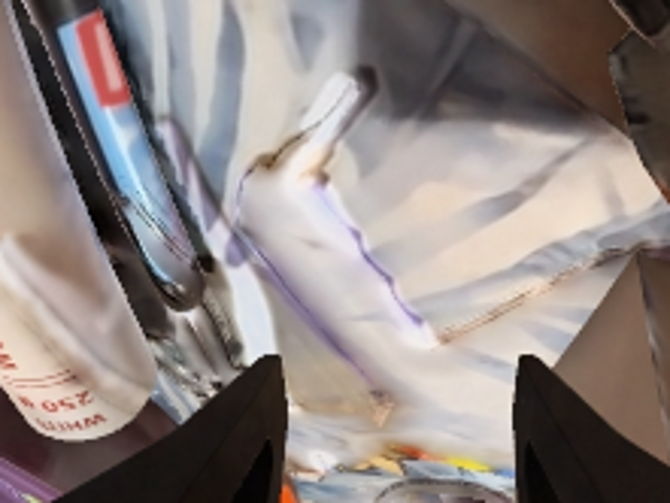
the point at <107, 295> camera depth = 232 mm.
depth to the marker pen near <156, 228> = 216 mm.
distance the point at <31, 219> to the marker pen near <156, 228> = 40 mm.
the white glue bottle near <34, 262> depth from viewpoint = 199 mm.
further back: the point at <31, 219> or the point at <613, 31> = The point at <31, 219>.
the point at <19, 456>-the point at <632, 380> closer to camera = The point at <632, 380>.
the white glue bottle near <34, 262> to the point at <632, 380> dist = 176 mm.
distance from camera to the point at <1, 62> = 171 mm.
